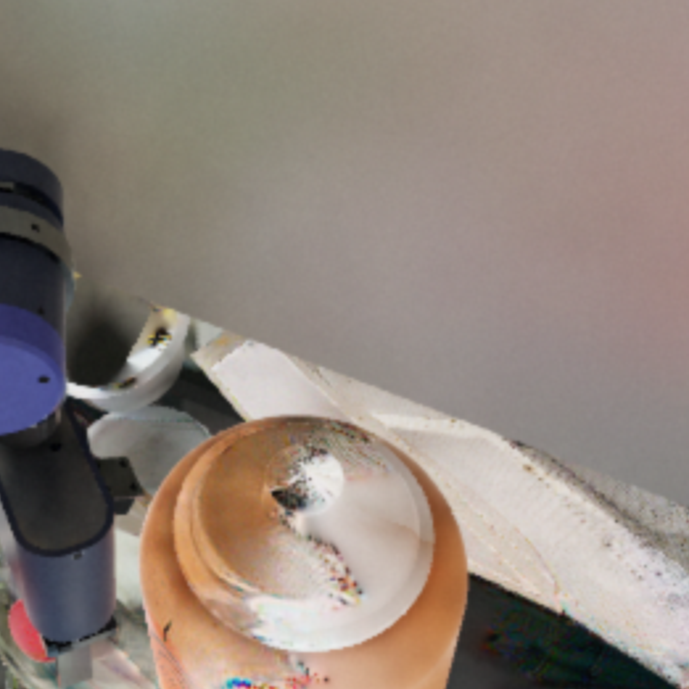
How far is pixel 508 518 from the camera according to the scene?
3.341 feet

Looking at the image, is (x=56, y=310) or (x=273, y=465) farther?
(x=273, y=465)

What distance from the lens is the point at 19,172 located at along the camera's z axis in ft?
1.80

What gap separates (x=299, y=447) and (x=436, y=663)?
14.0cm

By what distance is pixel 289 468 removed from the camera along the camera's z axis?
761 millimetres

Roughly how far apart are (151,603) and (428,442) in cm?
27.4

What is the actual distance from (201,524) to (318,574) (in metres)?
0.07

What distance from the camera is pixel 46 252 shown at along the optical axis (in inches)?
20.93

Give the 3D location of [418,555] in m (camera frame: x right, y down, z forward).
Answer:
(0.039, 0.114, 0.792)

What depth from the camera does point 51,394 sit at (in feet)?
1.70

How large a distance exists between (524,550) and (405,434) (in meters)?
0.12

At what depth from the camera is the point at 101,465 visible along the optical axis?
2.478ft

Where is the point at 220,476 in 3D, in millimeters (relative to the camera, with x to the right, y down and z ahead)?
(-70, 74, 798)

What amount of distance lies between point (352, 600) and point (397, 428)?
9.91 inches

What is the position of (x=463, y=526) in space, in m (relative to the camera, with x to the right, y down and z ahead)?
(0.083, 0.129, 1.039)

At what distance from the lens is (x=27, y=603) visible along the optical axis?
26.83 inches

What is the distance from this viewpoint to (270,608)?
75.6cm

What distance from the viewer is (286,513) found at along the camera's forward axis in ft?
2.51

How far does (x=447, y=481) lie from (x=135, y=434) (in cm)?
31.2
